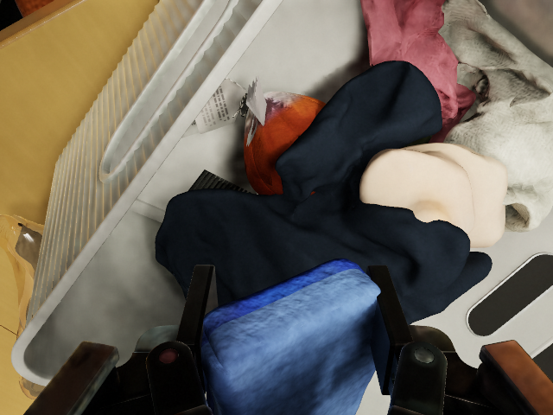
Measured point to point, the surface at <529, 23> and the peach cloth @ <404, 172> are 11 cm apart.
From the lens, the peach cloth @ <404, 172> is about 27 cm away.
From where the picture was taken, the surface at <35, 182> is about 33 cm away.
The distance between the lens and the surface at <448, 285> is 27 cm.
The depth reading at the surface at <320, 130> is 28 cm.
